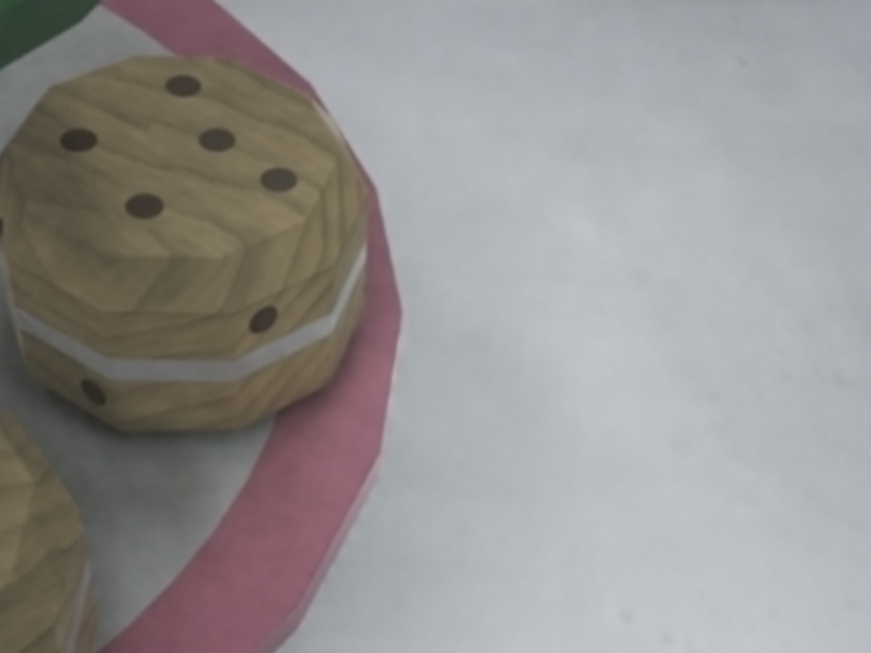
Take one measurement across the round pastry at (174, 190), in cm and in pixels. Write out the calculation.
True span ≈ 5.4 cm
Endpoints: (171, 432), (177, 55)
Apparent span = √((177 − 171)² + (432 − 55)²) = 377 px
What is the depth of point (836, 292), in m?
0.371
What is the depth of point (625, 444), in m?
0.335
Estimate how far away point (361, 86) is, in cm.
39.9
